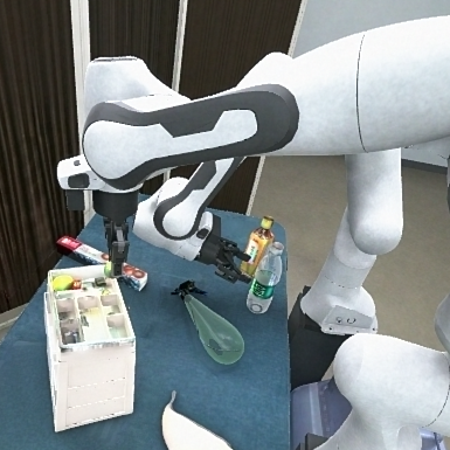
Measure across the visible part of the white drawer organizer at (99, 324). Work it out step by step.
Physical size ≈ 32.0 cm
Opposite edges: (83, 266), (98, 420)
Apparent size = √((98 − 83)² + (420 − 266)²) = 155 px
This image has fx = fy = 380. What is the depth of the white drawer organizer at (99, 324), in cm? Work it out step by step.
Distance from the camera = focal length × physical size / apparent size = 380 × 32.0 / 155 = 78.5 cm
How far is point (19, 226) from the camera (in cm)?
156.5
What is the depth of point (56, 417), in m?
0.745
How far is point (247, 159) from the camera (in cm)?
214.3
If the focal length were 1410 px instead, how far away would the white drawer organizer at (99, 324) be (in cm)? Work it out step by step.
Distance from the camera = focal length × physical size / apparent size = 1410 × 32.0 / 155 = 291.1 cm
